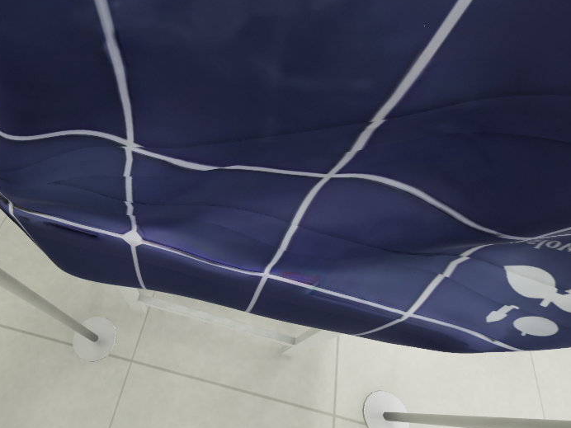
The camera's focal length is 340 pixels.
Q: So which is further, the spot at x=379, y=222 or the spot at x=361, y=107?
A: The spot at x=379, y=222
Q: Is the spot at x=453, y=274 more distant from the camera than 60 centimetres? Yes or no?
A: No
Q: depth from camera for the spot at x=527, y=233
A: 26.9 centimetres
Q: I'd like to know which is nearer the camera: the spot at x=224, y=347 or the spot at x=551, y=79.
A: The spot at x=551, y=79
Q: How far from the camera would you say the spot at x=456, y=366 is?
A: 117.9 centimetres
